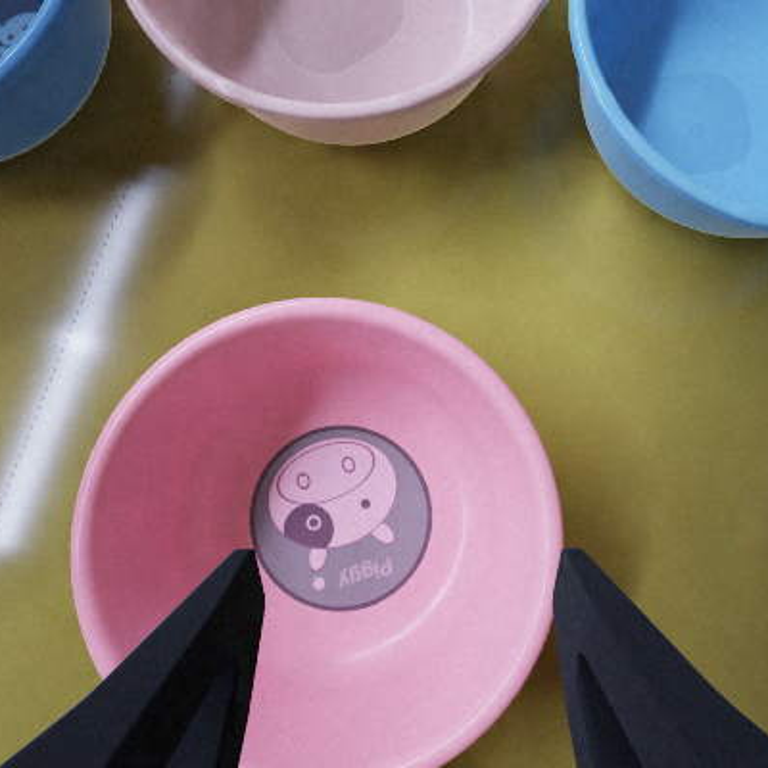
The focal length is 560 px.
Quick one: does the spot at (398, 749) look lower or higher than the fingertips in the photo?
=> lower
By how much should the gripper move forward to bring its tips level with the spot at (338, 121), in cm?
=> 37.9 cm
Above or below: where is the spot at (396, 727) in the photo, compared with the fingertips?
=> below
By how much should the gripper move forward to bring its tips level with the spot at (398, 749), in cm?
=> 11.6 cm
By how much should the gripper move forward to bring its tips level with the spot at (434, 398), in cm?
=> 32.7 cm
